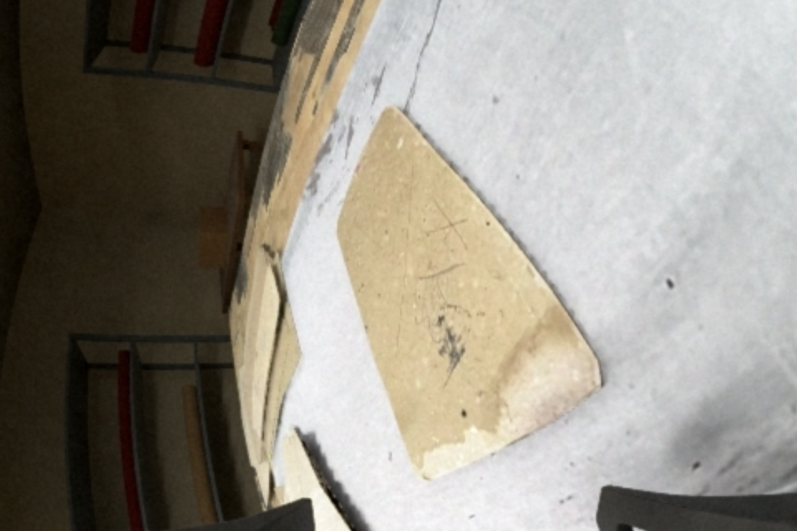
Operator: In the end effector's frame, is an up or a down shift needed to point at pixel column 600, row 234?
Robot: Up.
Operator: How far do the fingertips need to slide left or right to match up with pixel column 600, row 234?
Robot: 58 millimeters right.
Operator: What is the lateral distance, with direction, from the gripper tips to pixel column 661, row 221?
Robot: 72 millimeters right.
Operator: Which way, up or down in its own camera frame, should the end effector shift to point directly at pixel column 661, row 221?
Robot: Up.
